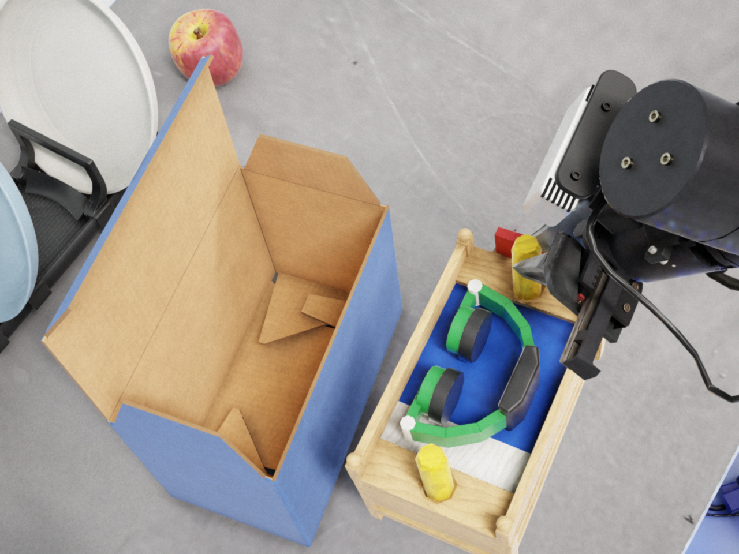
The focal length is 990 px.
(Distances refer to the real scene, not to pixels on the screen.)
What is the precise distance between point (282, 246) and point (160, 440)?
0.802ft

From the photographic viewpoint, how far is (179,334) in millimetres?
729

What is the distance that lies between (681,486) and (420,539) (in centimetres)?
20.5

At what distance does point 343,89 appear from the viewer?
0.993 m

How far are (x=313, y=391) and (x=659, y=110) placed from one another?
0.319m

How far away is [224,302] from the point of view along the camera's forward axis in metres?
0.796

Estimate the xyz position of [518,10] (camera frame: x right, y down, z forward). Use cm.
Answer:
(15.4, -27.5, 102.4)

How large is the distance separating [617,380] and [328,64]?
436mm

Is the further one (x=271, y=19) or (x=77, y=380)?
(x=271, y=19)

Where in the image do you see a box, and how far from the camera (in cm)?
(206,237), 73.0 cm

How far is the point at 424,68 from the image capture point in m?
0.997

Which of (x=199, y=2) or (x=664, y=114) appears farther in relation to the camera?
(x=199, y=2)

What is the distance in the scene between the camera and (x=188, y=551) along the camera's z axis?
773 millimetres

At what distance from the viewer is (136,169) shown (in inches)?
35.82

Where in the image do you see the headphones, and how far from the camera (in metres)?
(524, 386), 0.589 metres

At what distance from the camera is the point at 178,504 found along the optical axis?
2.602 ft

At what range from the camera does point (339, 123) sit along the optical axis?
3.189ft

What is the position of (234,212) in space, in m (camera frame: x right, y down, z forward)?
(-0.104, -0.050, 0.768)

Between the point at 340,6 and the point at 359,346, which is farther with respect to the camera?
the point at 340,6
